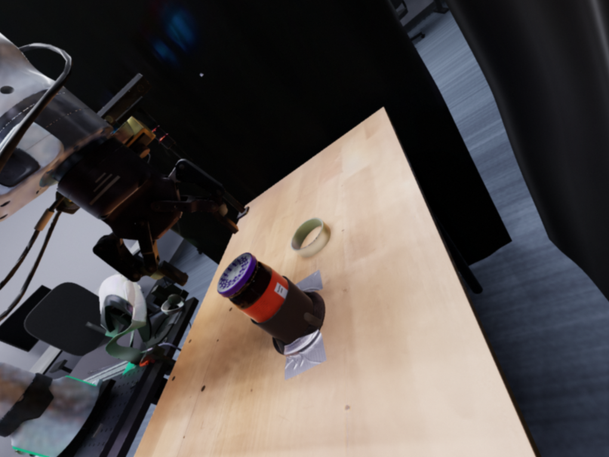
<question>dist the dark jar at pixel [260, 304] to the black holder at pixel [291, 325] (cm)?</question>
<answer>approx. 5.7 cm</answer>
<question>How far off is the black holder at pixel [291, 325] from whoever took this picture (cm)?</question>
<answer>approx. 38.2 cm</answer>
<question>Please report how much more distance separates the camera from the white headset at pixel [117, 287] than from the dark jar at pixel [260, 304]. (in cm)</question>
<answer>approx. 42.5 cm</answer>
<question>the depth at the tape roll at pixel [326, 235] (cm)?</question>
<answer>approx. 52.6 cm</answer>
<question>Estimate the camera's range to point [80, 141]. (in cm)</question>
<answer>approx. 24.6 cm</answer>
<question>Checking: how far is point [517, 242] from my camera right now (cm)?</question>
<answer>approx. 118.2 cm</answer>
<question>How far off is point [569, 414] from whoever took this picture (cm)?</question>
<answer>approx. 77.3 cm</answer>
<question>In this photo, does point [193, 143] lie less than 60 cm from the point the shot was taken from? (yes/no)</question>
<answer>no</answer>
